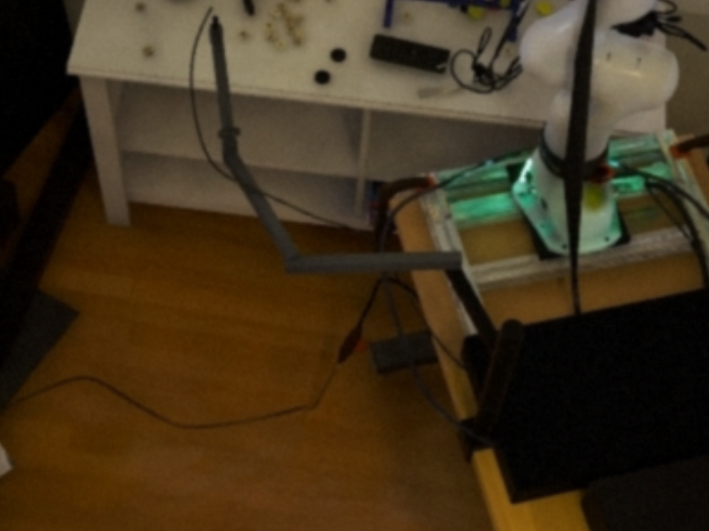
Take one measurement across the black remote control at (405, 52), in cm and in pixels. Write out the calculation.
True span: about 16.1 cm
Endpoints: (371, 45), (447, 62)
Span in pixels = sqrt((447 - 371)^2 + (62 - 45)^2) = 78 px
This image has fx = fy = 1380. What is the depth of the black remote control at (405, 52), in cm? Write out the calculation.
Distance from the camera = focal length * true span / span in pixels = 1380 * 16.1 / 78 = 284.8 cm
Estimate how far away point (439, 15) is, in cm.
291.2
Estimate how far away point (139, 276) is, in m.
3.277
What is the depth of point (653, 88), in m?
2.176
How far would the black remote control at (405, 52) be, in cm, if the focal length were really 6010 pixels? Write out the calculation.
Distance from the camera = focal length * true span / span in pixels = 6010 * 16.1 / 78 = 1240.5 cm
